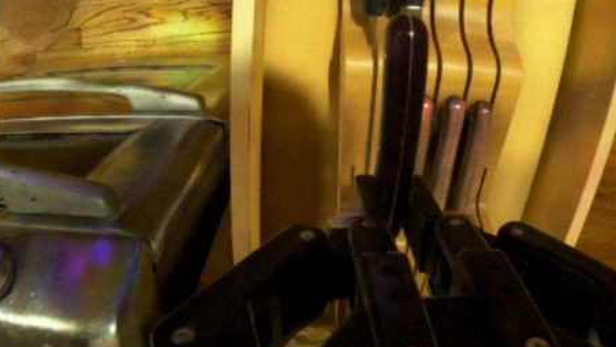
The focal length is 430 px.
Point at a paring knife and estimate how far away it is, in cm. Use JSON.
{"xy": [403, 63], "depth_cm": 12.4}
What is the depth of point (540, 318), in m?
0.081
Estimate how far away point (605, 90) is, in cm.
27.5
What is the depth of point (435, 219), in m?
0.134
